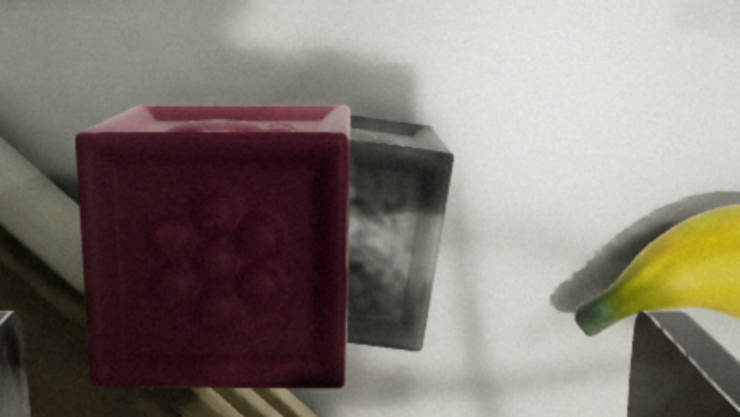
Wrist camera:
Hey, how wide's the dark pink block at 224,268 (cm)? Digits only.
5.3

